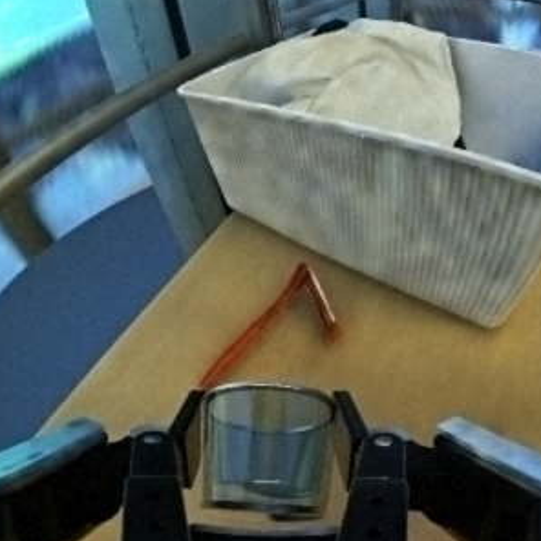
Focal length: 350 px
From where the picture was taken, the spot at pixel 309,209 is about twelve inches away.
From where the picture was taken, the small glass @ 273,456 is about four inches away.
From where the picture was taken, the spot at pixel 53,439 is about three inches away.
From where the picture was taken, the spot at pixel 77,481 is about three inches away.
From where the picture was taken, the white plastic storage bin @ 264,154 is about twelve inches away.
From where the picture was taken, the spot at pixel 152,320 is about thirteen inches away.
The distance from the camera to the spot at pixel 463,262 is nine inches.
